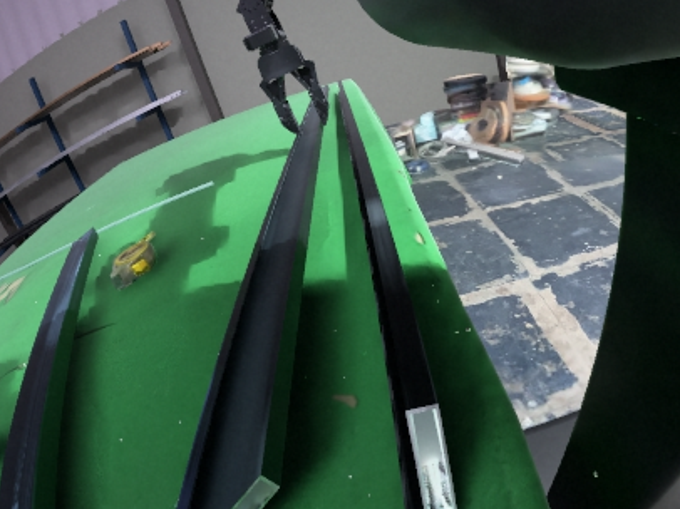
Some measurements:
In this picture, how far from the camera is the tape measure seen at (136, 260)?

Seen from the camera, the tape measure seen at (136, 260) lies at a depth of 0.441 metres.

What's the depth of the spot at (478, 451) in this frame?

The depth of the spot at (478, 451) is 0.166 metres.

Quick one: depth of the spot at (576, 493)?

In camera coordinates, the spot at (576, 493) has a depth of 0.355 metres.

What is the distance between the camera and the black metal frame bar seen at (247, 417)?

The scene depth at the black metal frame bar seen at (247, 417) is 0.183 metres.

